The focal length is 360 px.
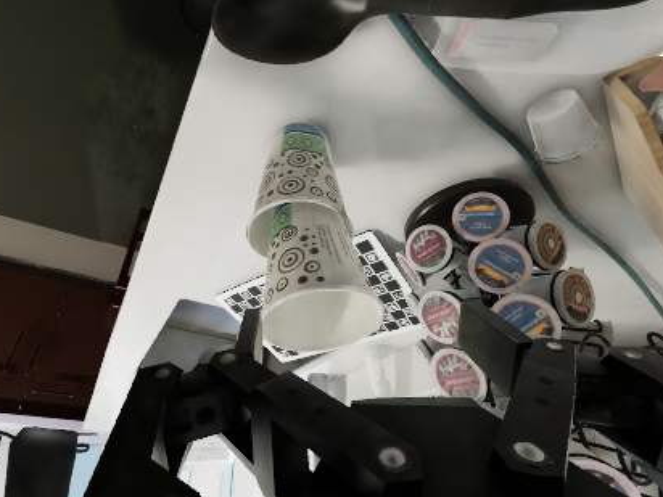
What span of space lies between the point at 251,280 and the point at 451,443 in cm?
50.2

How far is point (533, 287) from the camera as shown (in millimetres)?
352

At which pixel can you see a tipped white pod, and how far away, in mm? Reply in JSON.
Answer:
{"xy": [559, 129], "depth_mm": 327}

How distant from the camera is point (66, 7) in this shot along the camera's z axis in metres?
0.939

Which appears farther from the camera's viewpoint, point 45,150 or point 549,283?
point 45,150

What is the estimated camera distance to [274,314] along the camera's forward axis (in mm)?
275

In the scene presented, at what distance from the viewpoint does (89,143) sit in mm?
1298

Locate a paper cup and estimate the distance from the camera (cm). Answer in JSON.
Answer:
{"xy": [306, 251], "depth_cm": 24.5}

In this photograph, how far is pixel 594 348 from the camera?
1.144 feet

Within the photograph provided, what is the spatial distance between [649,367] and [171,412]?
0.431 feet

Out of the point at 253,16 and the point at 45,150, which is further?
the point at 45,150

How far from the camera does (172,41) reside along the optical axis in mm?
1046

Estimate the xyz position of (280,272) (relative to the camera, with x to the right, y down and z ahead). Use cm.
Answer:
(-3.8, 1.8, 24.1)

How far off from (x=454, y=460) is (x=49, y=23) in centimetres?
142.4

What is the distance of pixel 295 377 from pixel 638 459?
0.097 m

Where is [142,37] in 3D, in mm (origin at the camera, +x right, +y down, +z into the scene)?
(-585, -632, 1028)

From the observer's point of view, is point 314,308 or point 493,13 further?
point 314,308

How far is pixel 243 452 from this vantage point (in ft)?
0.321

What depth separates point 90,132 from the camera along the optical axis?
49.60 inches
